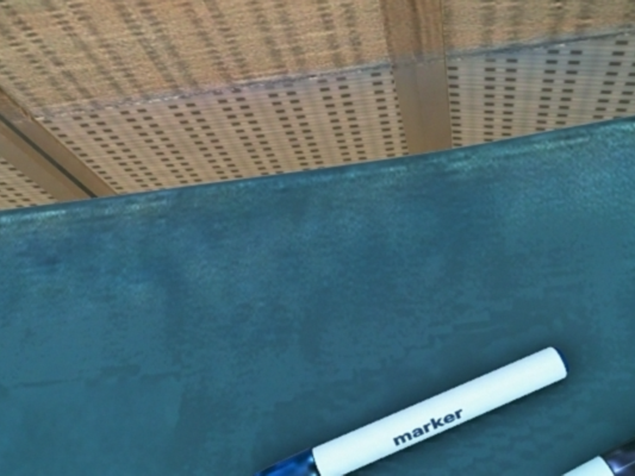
- 3D dist the spot at pixel (371, 344) to the white marker seen at (531, 376): 3 in
- the white marker seen at (531, 376) range from camera: 11 in
- farther item, the spot at pixel (416, 63) vs the spot at pixel (371, 344): the spot at pixel (416, 63)
- distance from camera to the spot at pixel (243, 370): 13 in
- lens-to-spot at pixel (175, 290) distance: 14 in
- camera range to the spot at pixel (398, 41): 30 in
- distance from camera to the spot at pixel (399, 390): 12 in
- the spot at pixel (512, 287) camera range: 12 in
